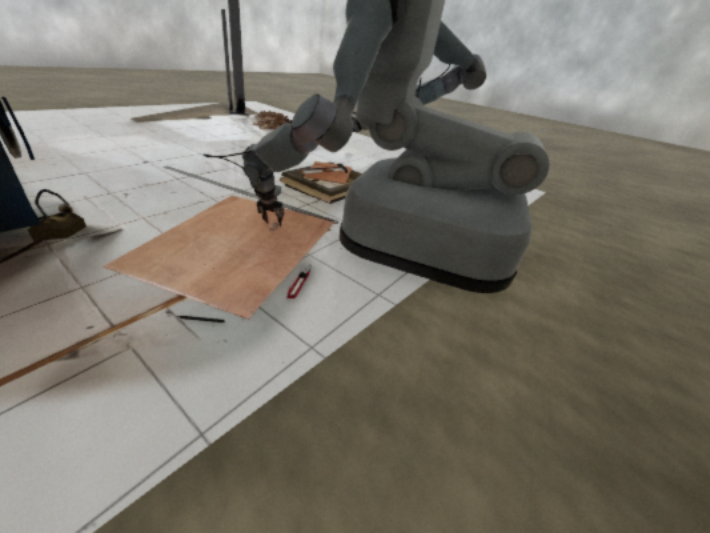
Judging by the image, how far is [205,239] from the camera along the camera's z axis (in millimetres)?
1146

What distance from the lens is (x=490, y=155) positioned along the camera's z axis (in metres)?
0.997

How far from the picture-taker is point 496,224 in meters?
0.943

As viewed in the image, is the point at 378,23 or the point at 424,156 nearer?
the point at 378,23

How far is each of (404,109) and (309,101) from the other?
0.400 m

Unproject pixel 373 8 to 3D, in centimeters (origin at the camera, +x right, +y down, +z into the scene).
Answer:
(4.1, -57.8, 73.4)

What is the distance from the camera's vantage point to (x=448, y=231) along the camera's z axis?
949 millimetres

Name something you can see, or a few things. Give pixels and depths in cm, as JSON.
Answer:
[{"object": "large plywood sheet", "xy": [229, 257], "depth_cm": 107.3}]

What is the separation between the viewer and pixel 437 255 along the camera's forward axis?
99.2cm

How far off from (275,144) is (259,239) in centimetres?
44.1

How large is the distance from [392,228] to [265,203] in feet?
1.513

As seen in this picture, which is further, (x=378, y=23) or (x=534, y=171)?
(x=534, y=171)

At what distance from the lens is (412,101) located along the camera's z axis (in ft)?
3.446

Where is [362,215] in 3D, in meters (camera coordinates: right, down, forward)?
(0.023, -0.160, 1.018)

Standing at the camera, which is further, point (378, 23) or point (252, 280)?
point (252, 280)

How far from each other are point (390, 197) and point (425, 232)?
150 millimetres

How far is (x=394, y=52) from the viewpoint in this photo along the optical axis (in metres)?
0.890

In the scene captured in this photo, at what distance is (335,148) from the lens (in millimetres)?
751
